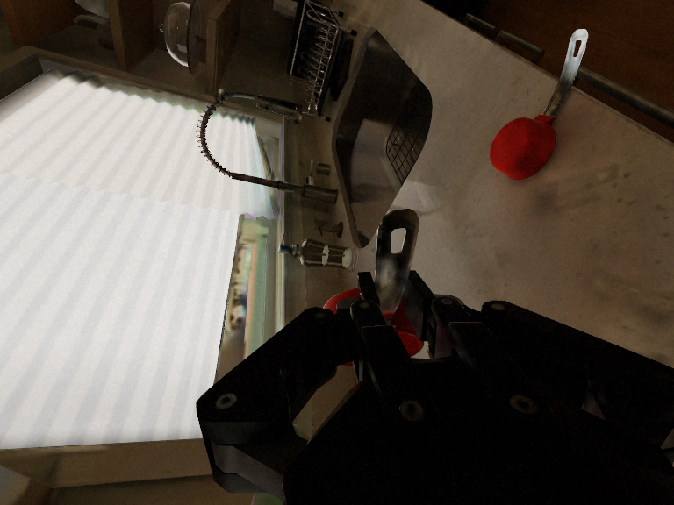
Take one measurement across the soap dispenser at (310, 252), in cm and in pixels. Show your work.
True span ≈ 19.4 cm
Opposite edges: (279, 245), (350, 262)
Span in pixels = sqrt((350 - 279)^2 + (262 - 245)^2) = 73 px
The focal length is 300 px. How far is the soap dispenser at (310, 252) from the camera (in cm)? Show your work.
Depth = focal length * true span / span in pixels = 300 * 19.4 / 73 = 79.7 cm
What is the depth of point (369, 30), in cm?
94.1
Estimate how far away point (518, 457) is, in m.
0.06
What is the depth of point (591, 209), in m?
0.27
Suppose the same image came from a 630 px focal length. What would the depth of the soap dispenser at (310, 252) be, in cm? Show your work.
Depth = focal length * true span / span in pixels = 630 * 19.4 / 73 = 167.4 cm
